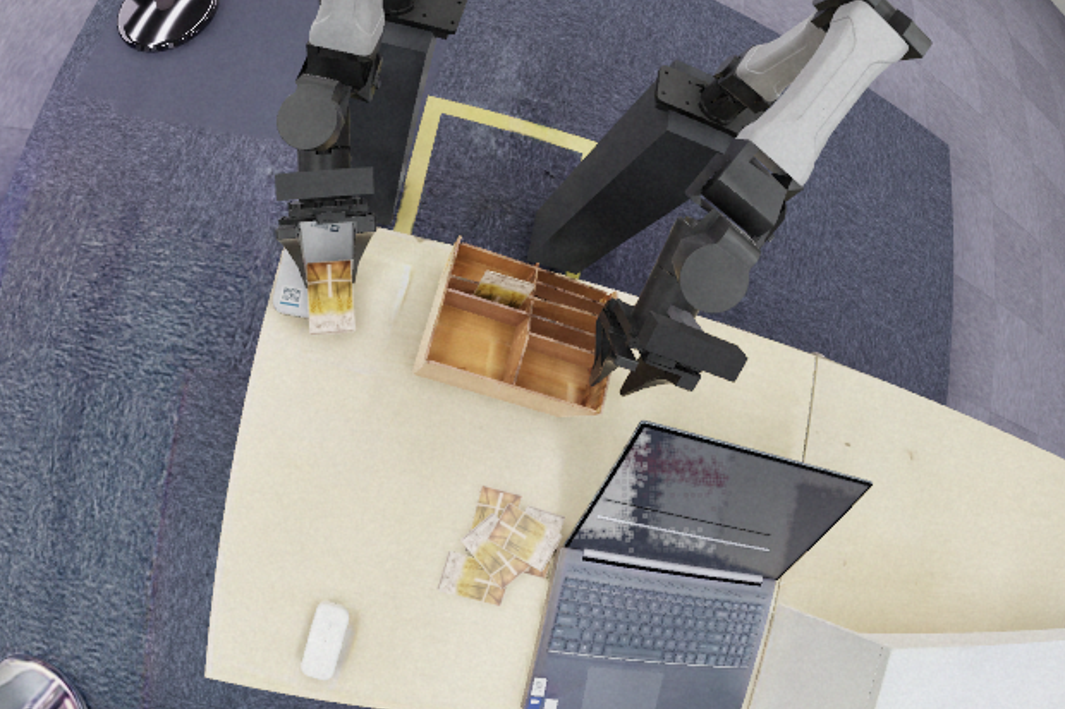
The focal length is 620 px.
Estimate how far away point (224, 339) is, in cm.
136.5
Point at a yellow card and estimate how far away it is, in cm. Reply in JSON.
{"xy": [334, 315], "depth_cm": 68.9}
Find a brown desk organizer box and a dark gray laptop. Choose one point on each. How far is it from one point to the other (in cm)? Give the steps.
Brown desk organizer box: at (485, 349), depth ≈ 69.1 cm
Dark gray laptop: at (691, 587), depth ≈ 81.9 cm
Difference across the image ≈ 42.2 cm
Depth difference = 81.9 - 69.1 = 12.8 cm
Straight-line distance = √(difference across the image² + depth difference²) = √(42.2² + 12.8²) = 44.1 cm
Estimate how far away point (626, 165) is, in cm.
96.4
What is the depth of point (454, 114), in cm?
152.4
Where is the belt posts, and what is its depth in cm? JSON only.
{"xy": [177, 9], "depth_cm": 128.4}
